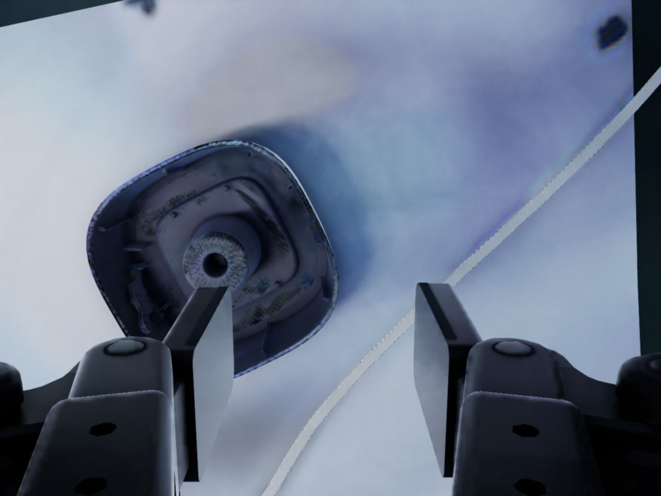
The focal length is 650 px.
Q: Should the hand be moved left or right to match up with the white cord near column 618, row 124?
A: Right
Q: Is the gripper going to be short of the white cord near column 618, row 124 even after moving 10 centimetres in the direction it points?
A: Yes
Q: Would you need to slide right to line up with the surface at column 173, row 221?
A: No
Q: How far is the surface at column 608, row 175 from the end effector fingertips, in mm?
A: 190 millimetres
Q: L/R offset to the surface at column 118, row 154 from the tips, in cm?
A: Left 8.6 centimetres
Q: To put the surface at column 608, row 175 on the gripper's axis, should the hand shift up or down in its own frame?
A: Up
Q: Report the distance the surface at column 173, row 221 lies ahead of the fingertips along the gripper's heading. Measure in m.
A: 0.131 metres
